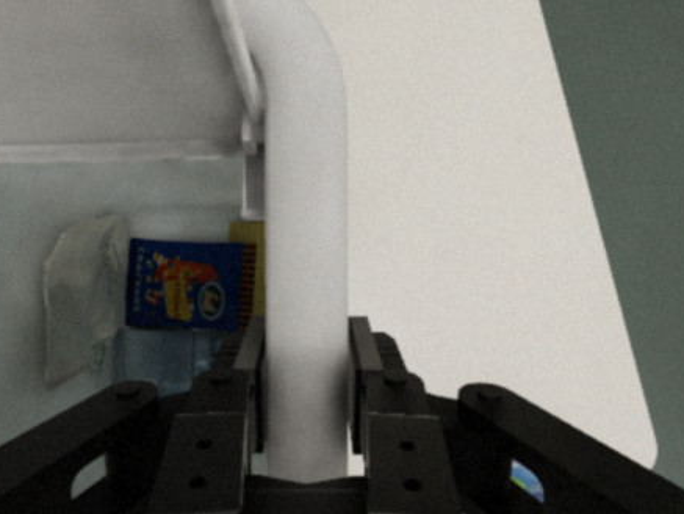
Please verify whether the lens is less than 0.04m from the spot at pixel (191, 444).
=> no
Please verify whether the lens is less than 0.84m from the crumpled plastic wrapper at (99, 262).
=> yes
Please verify whether the lens is less than 0.7m from the spot at pixel (622, 54).
=> no
Please verify whether the lens is less than 0.3m from the spot at pixel (414, 231).
=> no
Please verify whether the lens is less than 0.14m from the spot at pixel (424, 398).
=> yes
